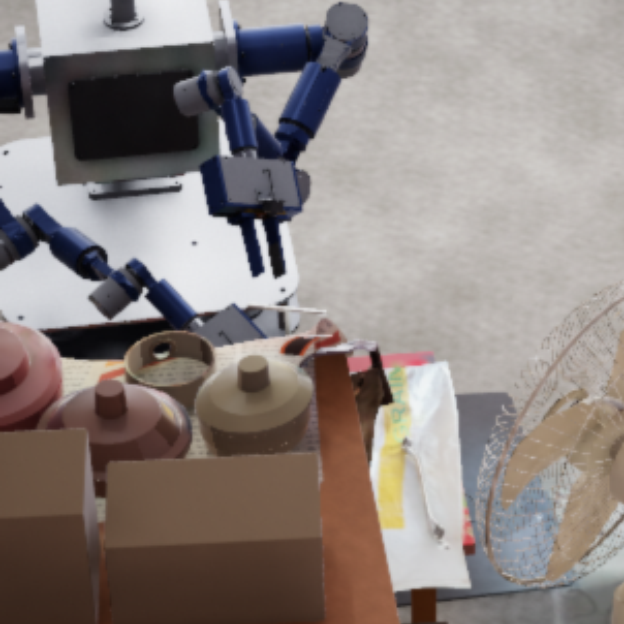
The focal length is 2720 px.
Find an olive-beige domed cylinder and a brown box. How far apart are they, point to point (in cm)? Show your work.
Olive-beige domed cylinder: pixel (261, 393), depth ≈ 367.8 cm
Brown box: pixel (176, 532), depth ≈ 339.3 cm
Offset in the image plane ≈ 18.7 cm
Depth offset = 367.8 - 339.3 = 28.5 cm
Total distance = sqrt(offset in the image plane^2 + depth offset^2) = sqrt(18.7^2 + 28.5^2) = 34.1 cm
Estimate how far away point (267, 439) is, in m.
3.671
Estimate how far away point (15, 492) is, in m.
3.354
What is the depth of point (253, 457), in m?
3.499
